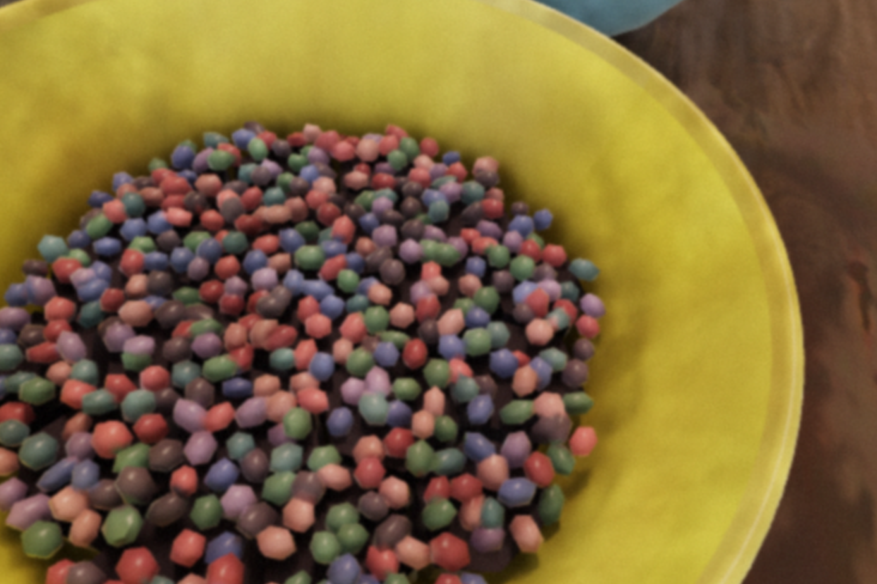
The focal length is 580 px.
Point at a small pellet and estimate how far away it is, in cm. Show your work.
Position in the image: (462, 519)
Endpoints: (412, 502), (542, 536)
Span in pixels = sqrt((542 - 412)**2 + (536 - 502)**2) = 134 px
Real span ~ 2.5 cm
Distance = focal length * real span / span in pixels = 580 * 2.5 / 134 = 10.8 cm
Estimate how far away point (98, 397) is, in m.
0.11
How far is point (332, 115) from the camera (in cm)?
16.7
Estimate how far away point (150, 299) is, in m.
0.12
